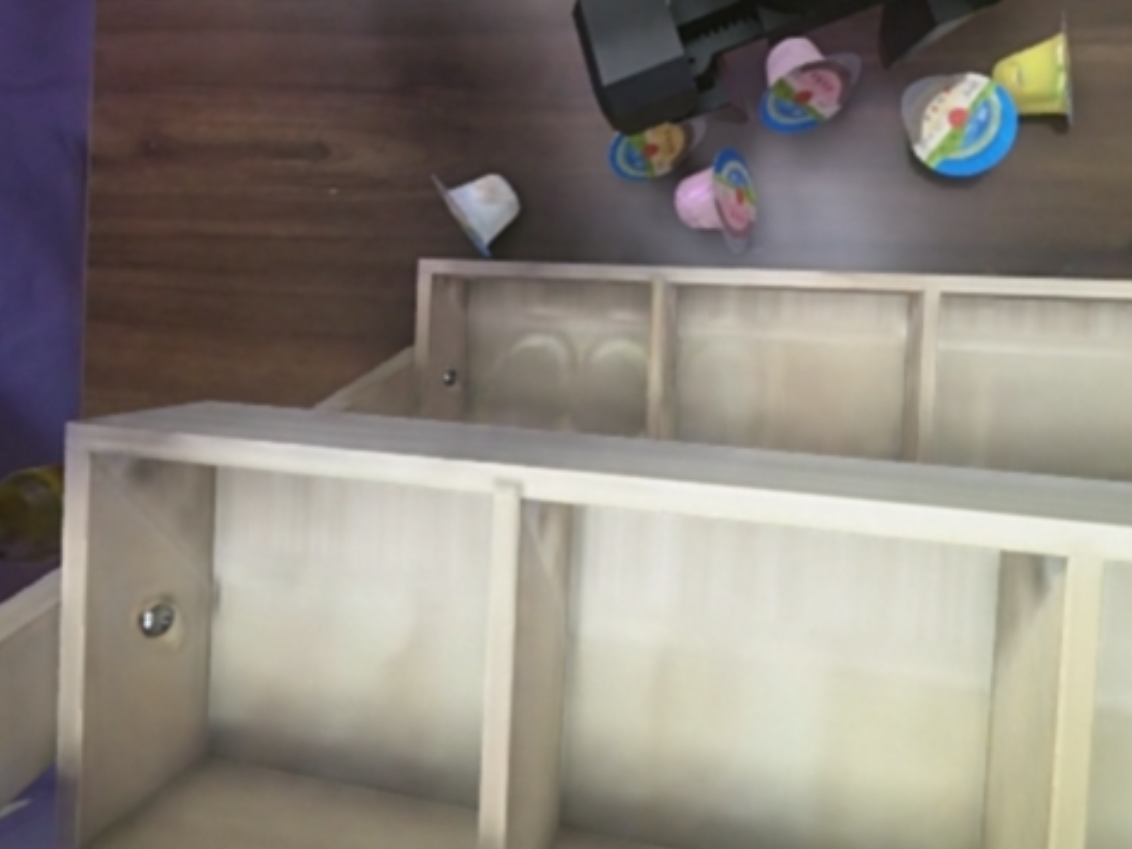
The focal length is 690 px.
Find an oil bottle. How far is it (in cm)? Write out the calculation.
Location: (13, 504)
Endpoints: (0, 479), (15, 563)
Apparent span = √((15 - 0)² + (563 - 479)²) = 85 px
Physical span ≈ 4.0 cm
Distance from the camera = focal length × physical span / apparent span = 690 × 4.0 / 85 = 32.5 cm
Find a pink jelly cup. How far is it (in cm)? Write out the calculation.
Location: (811, 80)
Endpoints: (794, 131), (817, 53)
Apparent span = √((817 - 794)² + (131 - 53)²) = 81 px
Physical span ≈ 4.4 cm
Distance from the camera = focal length × physical span / apparent span = 690 × 4.4 / 81 = 37.5 cm
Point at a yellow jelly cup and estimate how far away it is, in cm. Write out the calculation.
Location: (1049, 63)
Endpoints: (992, 72), (1069, 66)
Apparent span = √((1069 - 992)² + (72 - 66)²) = 77 px
Physical span ≈ 3.5 cm
Distance from the camera = focal length × physical span / apparent span = 690 × 3.5 / 77 = 31.4 cm
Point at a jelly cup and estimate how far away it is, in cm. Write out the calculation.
Location: (946, 113)
Endpoints: (959, 74), (959, 174)
Apparent span = 174 - 74 = 100 px
Physical span ≈ 4.9 cm
Distance from the camera = focal length × physical span / apparent span = 690 × 4.9 / 100 = 33.8 cm
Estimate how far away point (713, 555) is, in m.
0.21
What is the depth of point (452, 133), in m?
0.42
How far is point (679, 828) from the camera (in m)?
0.21
